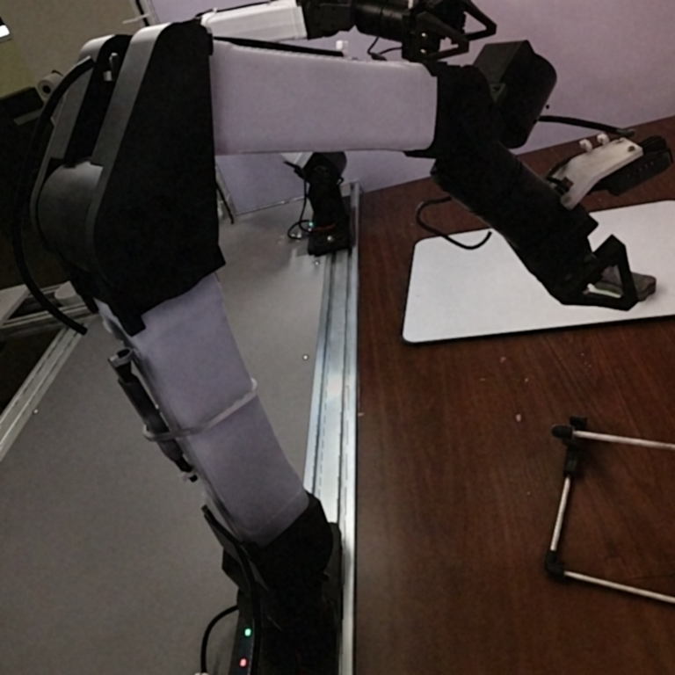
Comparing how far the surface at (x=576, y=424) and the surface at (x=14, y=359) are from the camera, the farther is the surface at (x=14, y=359).
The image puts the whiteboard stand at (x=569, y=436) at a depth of 0.464 metres.
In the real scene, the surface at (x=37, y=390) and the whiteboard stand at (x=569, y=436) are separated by 0.863 metres, point to point.
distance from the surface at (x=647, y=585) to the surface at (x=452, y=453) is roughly 0.217 metres
